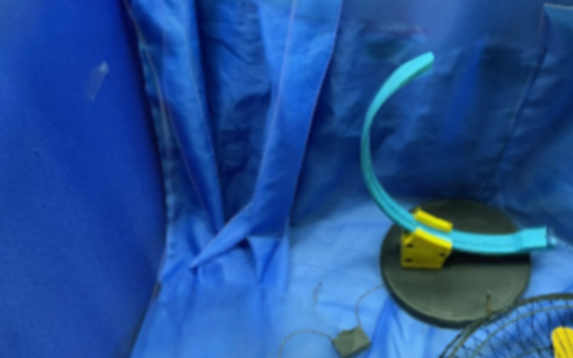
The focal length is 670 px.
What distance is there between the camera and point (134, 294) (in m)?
0.773

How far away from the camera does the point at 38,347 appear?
0.597 metres

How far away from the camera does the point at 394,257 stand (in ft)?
2.581

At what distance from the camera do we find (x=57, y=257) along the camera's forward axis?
61.8 cm

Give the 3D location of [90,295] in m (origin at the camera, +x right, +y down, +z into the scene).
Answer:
(-0.197, 0.118, 0.678)

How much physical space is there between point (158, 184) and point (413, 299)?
0.331m

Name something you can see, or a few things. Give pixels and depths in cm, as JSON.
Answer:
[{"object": "small rectangular box", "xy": [350, 350], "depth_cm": 71.6}]

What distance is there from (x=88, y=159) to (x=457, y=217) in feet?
1.411

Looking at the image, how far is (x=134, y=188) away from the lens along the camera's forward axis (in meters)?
0.759

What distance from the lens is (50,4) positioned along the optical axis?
1.944ft

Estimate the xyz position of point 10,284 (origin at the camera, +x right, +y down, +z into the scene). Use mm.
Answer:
(-225, 87, 556)

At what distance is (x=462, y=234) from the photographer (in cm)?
76.5

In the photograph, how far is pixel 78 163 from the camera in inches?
25.43
